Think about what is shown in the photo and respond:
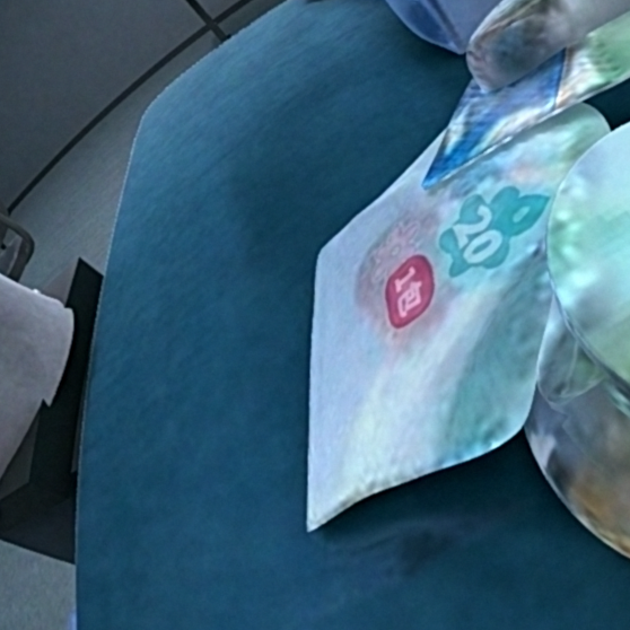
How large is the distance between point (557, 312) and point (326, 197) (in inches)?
6.80

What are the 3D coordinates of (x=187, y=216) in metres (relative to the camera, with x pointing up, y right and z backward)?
(0.062, -0.079, -0.310)

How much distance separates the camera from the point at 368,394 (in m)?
0.122

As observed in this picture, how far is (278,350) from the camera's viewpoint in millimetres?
194

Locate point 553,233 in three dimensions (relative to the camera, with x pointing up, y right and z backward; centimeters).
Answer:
(1.4, 3.9, -7.7)

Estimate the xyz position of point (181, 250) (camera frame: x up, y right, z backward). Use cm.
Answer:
(3.8, -7.7, -28.8)

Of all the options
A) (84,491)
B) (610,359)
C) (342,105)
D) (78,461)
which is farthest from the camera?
(342,105)

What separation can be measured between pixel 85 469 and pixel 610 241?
238 mm

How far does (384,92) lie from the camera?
0.875ft

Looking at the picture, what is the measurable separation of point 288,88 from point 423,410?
1.008 ft

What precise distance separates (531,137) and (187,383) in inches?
6.48

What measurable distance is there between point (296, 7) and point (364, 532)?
1.751ft

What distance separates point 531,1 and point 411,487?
137mm

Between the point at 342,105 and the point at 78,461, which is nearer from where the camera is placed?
the point at 78,461

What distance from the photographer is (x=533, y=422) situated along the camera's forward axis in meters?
0.088

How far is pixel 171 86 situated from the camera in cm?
57.2

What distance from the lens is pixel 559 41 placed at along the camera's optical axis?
0.383 feet

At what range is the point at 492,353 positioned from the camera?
0.086m

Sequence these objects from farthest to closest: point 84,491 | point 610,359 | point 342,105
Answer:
point 342,105
point 84,491
point 610,359

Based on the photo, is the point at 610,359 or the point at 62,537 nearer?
the point at 610,359

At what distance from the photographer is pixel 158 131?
1.552ft

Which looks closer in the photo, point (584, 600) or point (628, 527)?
point (628, 527)

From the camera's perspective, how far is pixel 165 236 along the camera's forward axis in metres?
0.313
